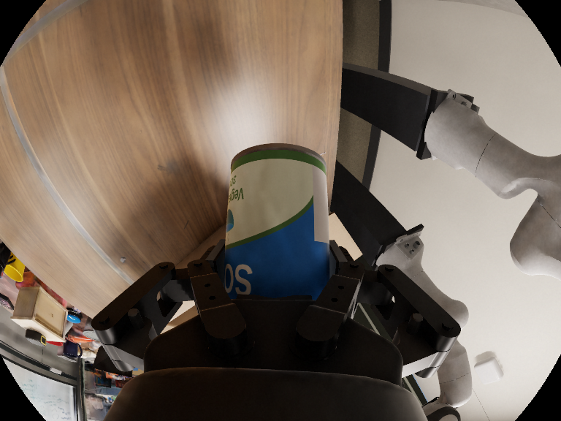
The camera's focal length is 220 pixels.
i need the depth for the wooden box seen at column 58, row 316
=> I'd say 13.4 inches.
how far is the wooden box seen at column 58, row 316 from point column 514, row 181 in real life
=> I get 44.5 inches.
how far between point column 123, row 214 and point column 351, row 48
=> Just about 53.8 inches.
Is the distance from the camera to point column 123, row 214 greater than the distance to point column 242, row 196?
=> Yes
